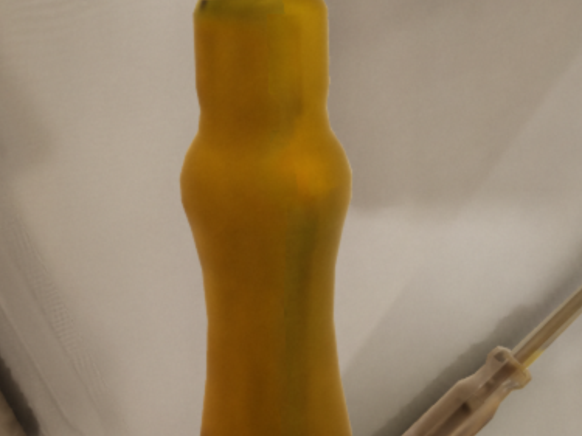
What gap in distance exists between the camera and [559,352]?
18.0 centimetres

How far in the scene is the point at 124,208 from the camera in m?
0.16

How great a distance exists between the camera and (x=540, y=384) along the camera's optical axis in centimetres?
18.4

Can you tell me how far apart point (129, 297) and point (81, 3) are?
0.213 ft

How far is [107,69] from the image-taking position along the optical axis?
15.1 centimetres

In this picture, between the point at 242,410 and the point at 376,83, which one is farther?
the point at 376,83

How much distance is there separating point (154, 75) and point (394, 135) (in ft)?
0.17

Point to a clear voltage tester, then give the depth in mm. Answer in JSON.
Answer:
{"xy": [457, 416], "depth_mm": 173}

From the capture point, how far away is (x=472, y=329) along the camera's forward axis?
177 millimetres

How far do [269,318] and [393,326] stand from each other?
3.34 inches

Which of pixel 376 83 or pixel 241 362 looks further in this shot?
pixel 376 83

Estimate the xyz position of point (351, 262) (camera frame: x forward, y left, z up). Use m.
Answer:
(0.170, -0.014, -0.010)

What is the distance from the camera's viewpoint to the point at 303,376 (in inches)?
3.94

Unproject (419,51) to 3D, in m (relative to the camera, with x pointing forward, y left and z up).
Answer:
(0.153, -0.026, 0.034)

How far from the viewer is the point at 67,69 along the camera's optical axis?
0.15m

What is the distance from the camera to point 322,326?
10.1 cm

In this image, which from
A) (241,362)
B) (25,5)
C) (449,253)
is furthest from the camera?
(449,253)
